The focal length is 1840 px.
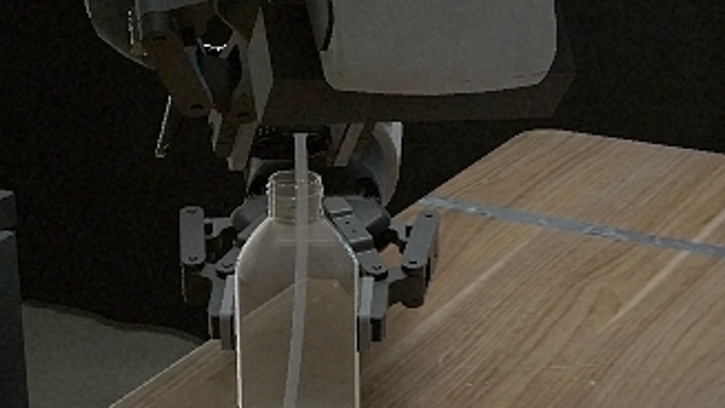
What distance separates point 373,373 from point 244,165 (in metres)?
0.444

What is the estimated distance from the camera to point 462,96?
0.536m

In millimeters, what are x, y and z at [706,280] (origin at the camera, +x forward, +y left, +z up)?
(1255, -235, -52)

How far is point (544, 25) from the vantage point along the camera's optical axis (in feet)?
1.673

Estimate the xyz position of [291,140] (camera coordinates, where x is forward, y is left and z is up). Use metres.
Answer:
(0.712, 0.027, 0.024)

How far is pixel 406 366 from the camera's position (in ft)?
3.692

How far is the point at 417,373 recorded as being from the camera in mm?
1116

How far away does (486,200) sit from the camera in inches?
55.63

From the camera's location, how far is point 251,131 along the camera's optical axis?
67.0 cm

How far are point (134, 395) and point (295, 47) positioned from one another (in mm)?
605

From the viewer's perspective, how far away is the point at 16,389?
138.9cm

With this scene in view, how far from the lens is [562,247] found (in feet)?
4.322

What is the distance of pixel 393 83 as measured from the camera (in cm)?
50.4

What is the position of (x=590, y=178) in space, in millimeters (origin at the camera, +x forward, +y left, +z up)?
(1461, -181, 20)
